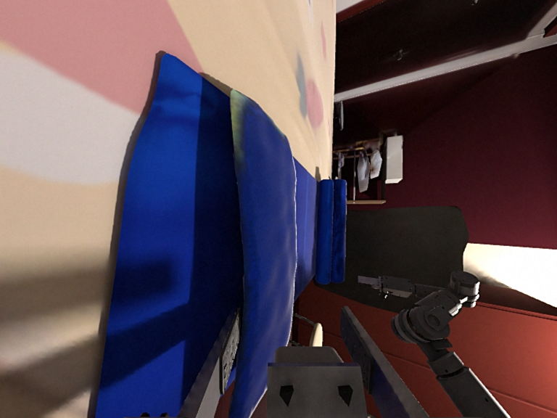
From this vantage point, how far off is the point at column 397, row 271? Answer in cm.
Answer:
About 76.6 centimetres
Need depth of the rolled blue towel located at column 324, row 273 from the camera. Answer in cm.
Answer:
About 47.3 centimetres
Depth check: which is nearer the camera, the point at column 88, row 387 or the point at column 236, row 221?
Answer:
The point at column 88, row 387
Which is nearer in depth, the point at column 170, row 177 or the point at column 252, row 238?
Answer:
The point at column 170, row 177
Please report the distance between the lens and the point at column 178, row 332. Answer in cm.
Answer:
About 11.6 centimetres
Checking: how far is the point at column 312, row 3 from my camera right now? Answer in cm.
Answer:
About 45.2 centimetres
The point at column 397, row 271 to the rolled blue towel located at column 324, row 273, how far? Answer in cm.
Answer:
About 53.1 centimetres
